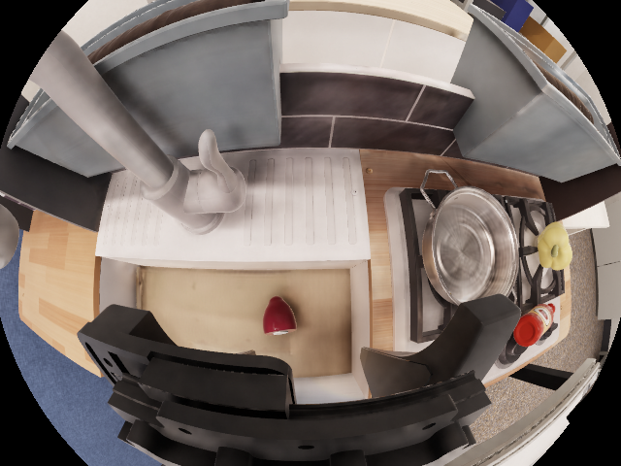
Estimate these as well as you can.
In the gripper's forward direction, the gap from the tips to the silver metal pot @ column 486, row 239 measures 4 centimeters.
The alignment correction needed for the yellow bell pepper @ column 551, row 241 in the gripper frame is 25 centimeters right and 8 centimeters up.
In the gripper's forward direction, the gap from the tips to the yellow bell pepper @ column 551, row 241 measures 1 centimeter.
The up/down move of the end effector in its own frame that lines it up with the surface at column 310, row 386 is 11 centimeters down.
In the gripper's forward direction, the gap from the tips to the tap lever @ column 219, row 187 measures 4 centimeters.
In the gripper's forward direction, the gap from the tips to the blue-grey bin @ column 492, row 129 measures 2 centimeters.
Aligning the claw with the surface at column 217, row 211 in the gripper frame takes 7 centimeters left and 9 centimeters up.
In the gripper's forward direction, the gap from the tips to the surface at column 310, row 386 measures 4 centimeters.
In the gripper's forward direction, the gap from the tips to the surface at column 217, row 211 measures 4 centimeters.
